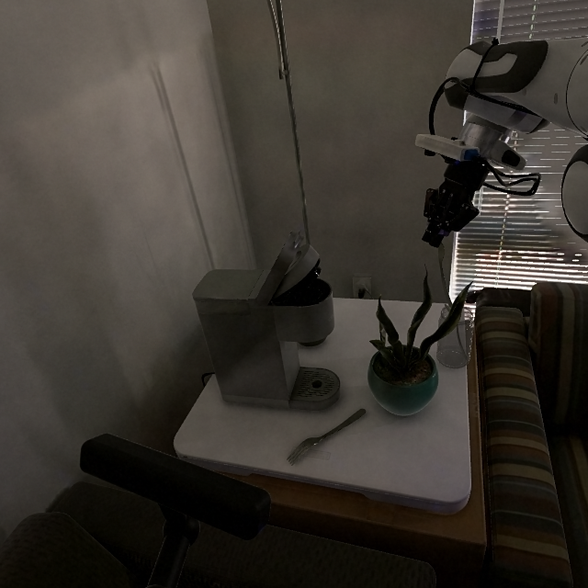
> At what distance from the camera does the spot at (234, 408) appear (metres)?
1.025
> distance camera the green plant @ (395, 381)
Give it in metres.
0.907
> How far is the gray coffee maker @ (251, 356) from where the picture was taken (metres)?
0.938
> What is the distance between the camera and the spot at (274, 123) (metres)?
1.511
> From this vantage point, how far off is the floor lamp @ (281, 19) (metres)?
1.059
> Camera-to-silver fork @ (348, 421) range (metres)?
0.951
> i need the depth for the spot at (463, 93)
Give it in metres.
0.693
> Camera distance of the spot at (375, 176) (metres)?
1.515
